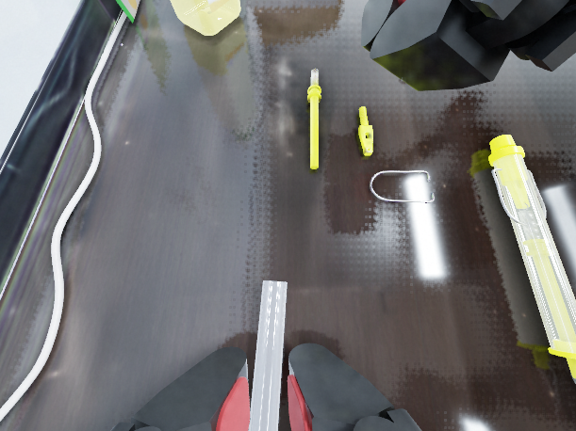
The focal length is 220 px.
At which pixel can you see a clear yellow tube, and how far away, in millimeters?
(533,223), 170 millimeters

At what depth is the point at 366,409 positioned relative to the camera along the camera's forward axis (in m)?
0.092

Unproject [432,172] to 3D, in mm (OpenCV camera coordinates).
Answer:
(135, -40, 207)

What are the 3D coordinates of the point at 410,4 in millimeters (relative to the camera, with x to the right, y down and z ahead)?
(60, -104, 108)

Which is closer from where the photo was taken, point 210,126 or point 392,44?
point 392,44

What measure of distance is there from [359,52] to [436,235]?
0.754 ft

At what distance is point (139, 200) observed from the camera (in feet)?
0.657

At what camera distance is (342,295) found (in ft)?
0.561

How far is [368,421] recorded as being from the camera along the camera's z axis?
8.6 centimetres

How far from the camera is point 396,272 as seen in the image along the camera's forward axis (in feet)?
0.580

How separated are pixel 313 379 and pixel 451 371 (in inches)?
4.51

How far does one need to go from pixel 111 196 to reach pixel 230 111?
0.145 m

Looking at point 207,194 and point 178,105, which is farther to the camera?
point 178,105

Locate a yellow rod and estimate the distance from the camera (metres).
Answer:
(312,99), 0.226 metres

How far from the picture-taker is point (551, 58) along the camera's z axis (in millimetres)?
78

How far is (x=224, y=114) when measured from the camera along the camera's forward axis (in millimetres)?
233

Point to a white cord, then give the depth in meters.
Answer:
(67, 211), 0.188 meters

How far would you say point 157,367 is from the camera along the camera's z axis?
6.12 inches

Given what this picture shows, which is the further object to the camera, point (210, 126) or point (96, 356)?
point (210, 126)

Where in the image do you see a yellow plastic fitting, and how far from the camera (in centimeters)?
[368,129], 21.7 centimeters

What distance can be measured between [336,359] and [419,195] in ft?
0.511
